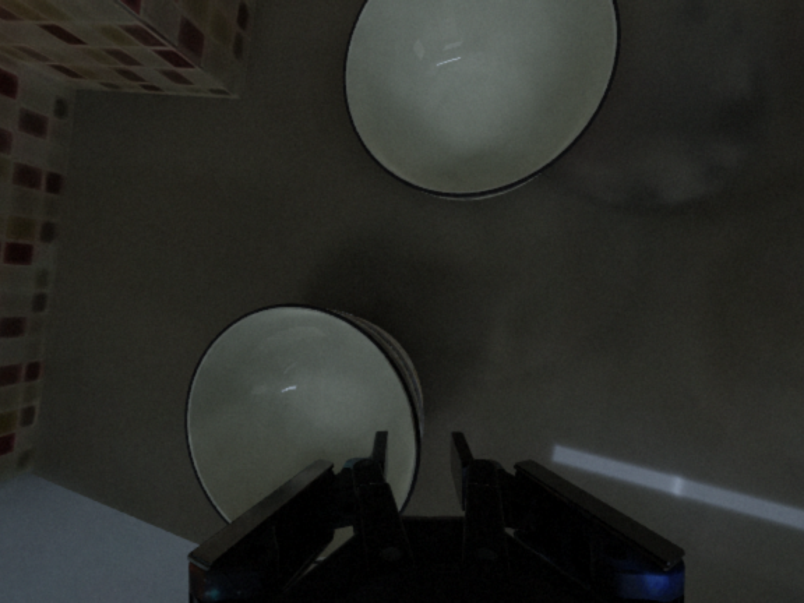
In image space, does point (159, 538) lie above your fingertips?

No.

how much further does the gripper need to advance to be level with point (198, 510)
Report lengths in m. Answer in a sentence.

To be level with point (198, 510), the gripper must still advance 0.147 metres.

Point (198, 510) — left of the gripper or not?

yes

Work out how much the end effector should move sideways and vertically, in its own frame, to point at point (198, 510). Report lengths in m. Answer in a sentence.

The sideways and vertical offset from the gripper's axis to point (198, 510) is 0.209 metres left and 0.129 metres down.

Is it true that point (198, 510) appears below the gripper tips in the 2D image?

Yes.

